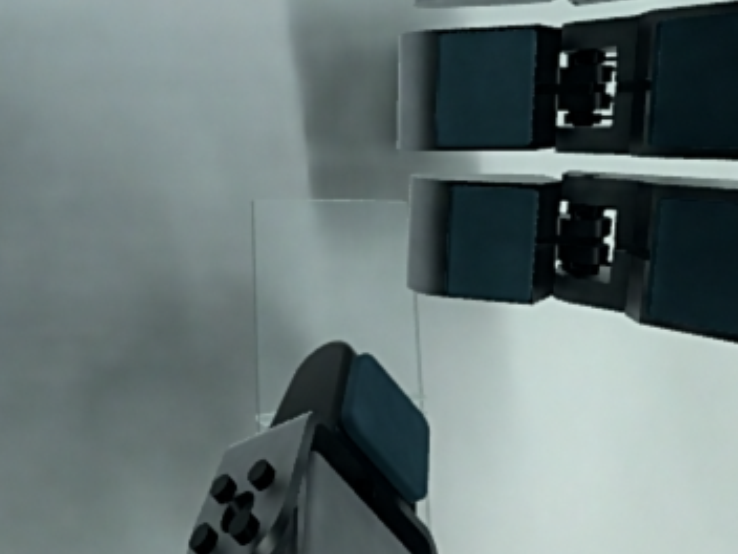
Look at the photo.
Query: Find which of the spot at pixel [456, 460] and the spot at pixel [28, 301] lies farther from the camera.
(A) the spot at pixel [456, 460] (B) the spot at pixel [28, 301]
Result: A
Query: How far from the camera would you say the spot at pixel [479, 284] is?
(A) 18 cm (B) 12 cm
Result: B
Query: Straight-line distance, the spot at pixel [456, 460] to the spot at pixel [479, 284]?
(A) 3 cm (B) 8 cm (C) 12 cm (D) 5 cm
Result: B
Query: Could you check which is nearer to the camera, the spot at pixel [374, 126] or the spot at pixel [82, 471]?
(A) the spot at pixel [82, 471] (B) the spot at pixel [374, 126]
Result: A
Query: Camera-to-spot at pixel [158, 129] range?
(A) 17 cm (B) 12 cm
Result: B
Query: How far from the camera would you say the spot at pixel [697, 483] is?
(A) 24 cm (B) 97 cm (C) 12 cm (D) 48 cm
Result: A
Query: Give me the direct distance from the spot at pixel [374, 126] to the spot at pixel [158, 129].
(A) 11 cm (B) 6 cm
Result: B
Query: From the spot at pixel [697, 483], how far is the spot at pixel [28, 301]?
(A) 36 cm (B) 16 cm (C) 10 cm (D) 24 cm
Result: D
